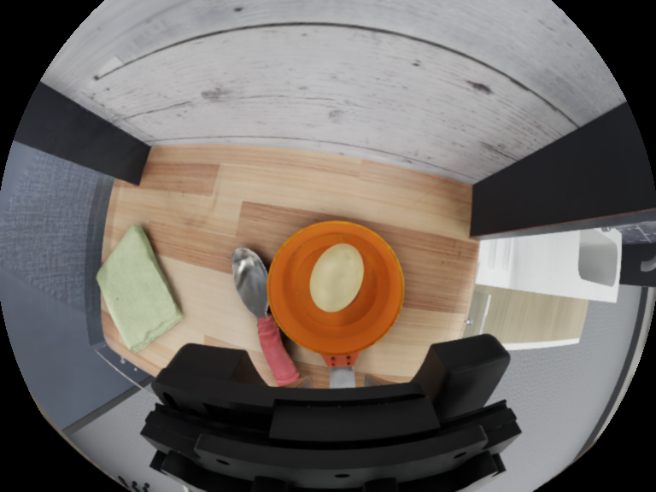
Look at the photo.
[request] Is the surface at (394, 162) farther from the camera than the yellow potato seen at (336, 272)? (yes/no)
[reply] yes
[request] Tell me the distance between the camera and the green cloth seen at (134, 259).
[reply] 6.6 inches
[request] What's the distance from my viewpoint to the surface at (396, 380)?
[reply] 6.5 inches
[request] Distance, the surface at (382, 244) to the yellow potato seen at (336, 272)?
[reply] 1.4 inches
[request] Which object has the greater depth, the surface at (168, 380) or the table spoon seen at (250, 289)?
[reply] the table spoon seen at (250, 289)
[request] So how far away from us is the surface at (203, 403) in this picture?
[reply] 1.4 inches
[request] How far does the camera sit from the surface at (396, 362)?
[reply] 6.5 inches
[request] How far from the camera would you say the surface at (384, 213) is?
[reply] 6.7 inches
